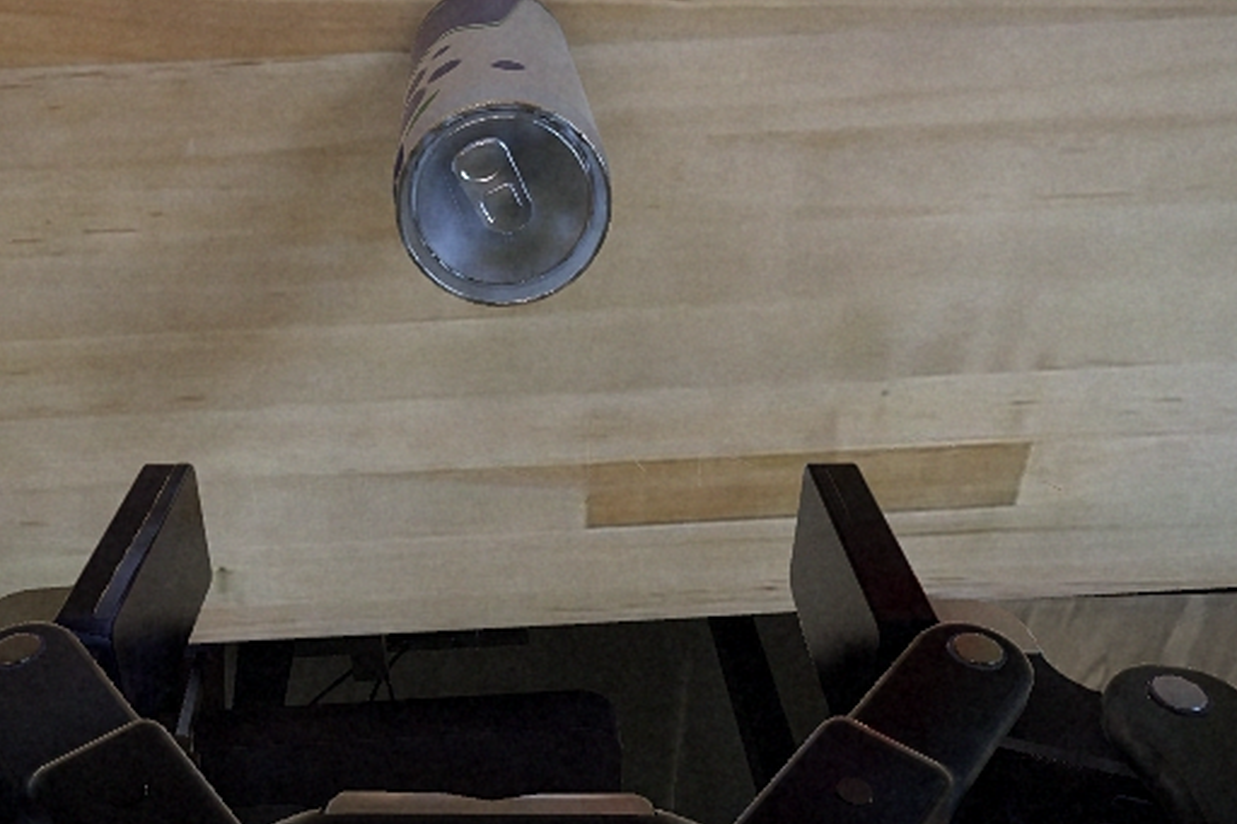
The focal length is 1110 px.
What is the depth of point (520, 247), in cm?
26.7
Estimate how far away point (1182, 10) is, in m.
0.376
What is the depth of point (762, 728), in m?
0.961
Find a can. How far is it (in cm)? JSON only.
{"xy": [494, 177], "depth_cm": 25.6}
